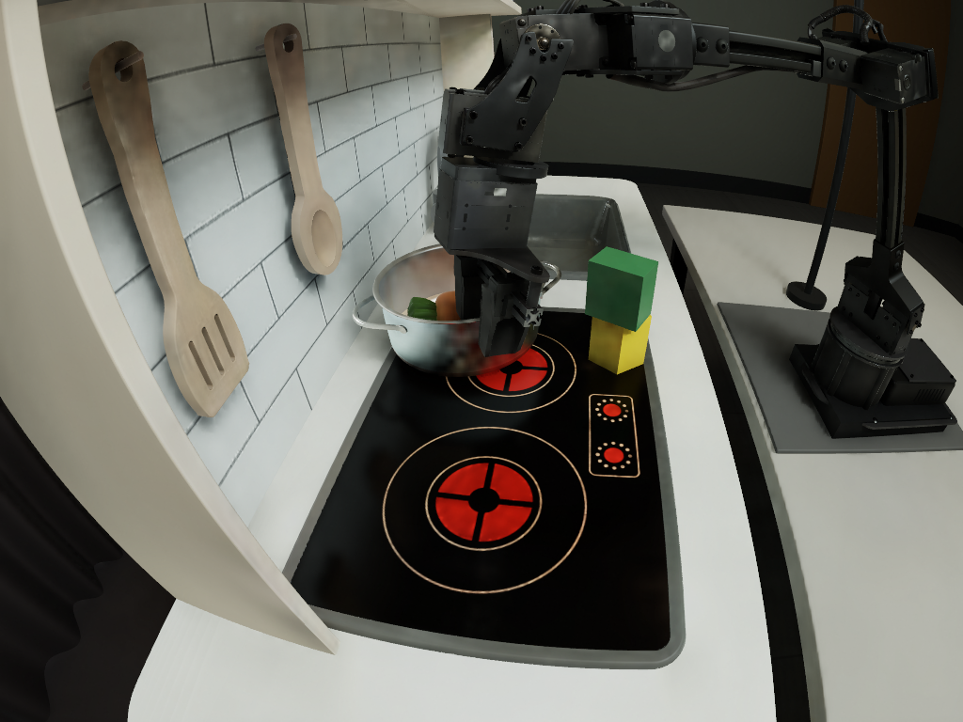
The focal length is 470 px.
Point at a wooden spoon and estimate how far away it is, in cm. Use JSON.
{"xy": [325, 237], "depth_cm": 27.0}
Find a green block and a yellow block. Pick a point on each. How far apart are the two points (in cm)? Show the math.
Green block: at (613, 294), depth: about 27.8 cm
Yellow block: at (618, 359), depth: about 30.5 cm
Difference in the image plane: about 4.1 cm
Depth difference = 30.5 - 27.8 = 2.7 cm
Straight-line distance = sqrt(difference in the image plane^2 + depth difference^2) = sqrt(4.1^2 + 2.7^2) = 4.9 cm
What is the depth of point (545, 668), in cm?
16.9
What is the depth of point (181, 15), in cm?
13.9
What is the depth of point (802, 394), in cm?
44.8
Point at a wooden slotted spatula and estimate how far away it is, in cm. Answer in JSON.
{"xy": [196, 311], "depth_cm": 16.3}
